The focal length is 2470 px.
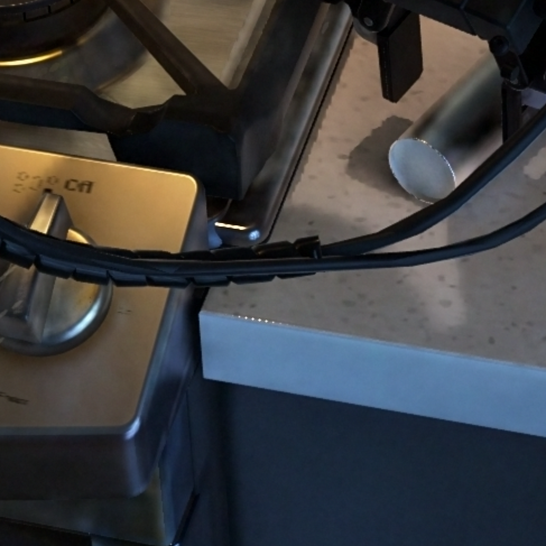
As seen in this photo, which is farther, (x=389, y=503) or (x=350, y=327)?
(x=389, y=503)

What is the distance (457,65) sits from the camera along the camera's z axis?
1.026m

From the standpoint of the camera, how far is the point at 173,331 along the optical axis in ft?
2.994

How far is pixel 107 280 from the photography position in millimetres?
686

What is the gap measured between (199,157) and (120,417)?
4.47 inches

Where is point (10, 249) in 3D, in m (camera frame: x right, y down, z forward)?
(-0.070, -0.006, 0.658)

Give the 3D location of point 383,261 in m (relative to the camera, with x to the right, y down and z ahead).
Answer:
(0.032, -0.003, 0.716)

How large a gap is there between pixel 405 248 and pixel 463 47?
0.410 feet

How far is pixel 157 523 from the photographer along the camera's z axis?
37.77 inches

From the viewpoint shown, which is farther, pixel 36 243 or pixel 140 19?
pixel 140 19

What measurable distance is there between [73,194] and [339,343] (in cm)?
11.5

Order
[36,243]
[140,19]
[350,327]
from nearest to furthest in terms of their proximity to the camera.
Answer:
[36,243] < [350,327] < [140,19]

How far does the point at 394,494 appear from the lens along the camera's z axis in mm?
1017

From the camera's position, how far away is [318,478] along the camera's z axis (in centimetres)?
102.3

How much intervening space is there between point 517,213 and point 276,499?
17.1 centimetres

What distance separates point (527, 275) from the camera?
36.82 inches

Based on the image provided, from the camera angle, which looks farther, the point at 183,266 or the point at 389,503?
the point at 389,503

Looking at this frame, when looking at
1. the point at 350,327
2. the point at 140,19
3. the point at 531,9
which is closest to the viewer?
the point at 531,9

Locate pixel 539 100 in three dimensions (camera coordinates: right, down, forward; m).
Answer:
(0.100, -0.065, 0.926)

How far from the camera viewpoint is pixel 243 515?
1.053 meters

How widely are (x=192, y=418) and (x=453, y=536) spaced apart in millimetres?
135

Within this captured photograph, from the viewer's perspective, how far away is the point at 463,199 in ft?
2.329

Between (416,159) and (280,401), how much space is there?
116mm
